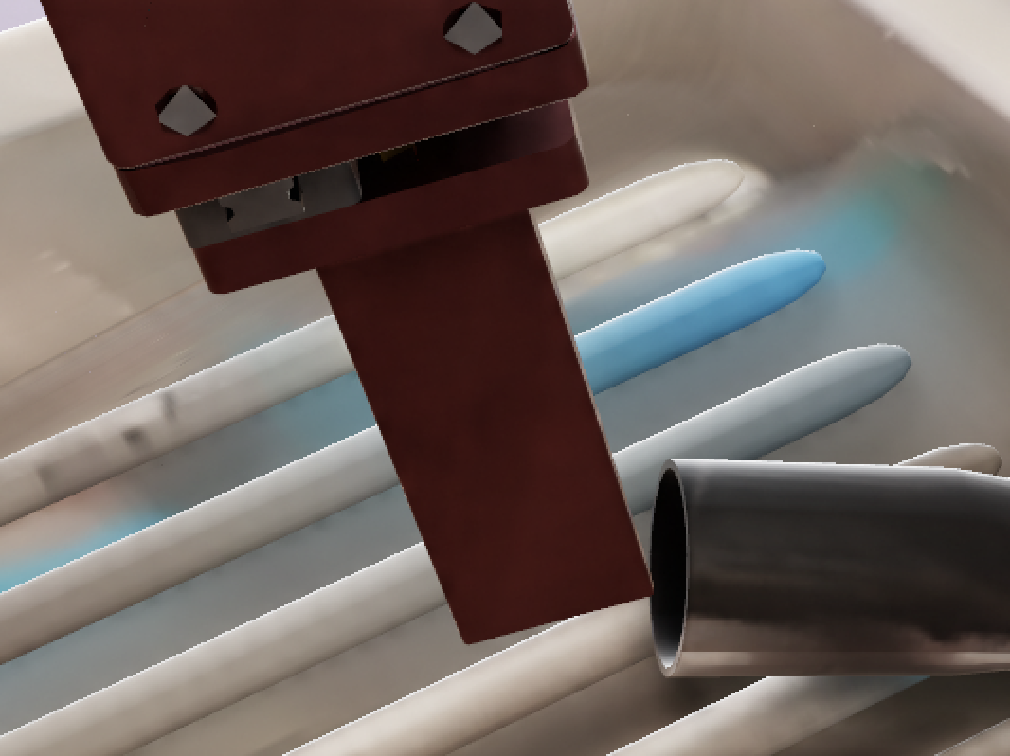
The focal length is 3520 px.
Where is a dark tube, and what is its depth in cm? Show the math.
Position in the image: (819, 592)
Opposite edges: (829, 464), (829, 675)
Apparent span = 675 − 464 = 211 px
Actual span ≈ 3.3 cm
Distance = focal length × actual span ÷ apparent span = 3520 × 3.3 ÷ 211 = 55.1 cm
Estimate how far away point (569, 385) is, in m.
0.37
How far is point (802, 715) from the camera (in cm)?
56.1
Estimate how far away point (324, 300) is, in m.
0.62
